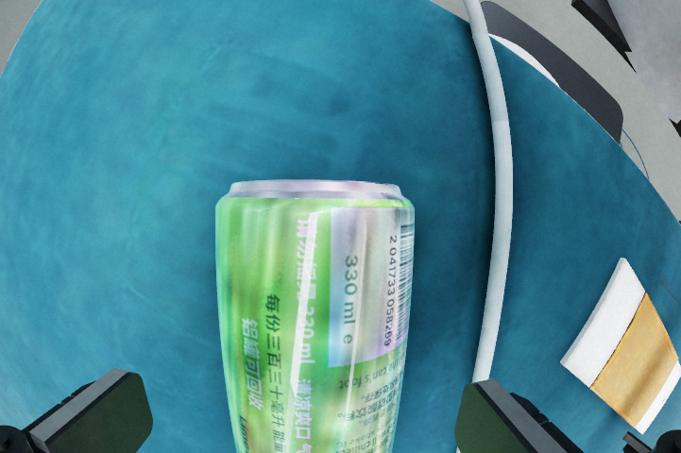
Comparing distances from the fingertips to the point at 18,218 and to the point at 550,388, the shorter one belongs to the point at 550,388.
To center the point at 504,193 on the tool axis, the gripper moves 7.9 centimeters to the right and 5.9 centimeters up.
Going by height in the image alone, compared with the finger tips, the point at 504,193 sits higher.
